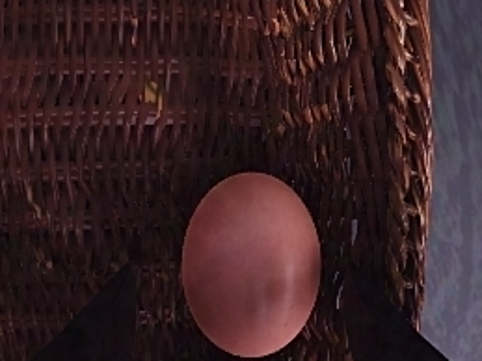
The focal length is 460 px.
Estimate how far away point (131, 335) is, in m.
0.13
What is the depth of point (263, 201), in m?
0.13
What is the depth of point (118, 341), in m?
0.12
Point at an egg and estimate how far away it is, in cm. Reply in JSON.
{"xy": [268, 298], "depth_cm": 12.7}
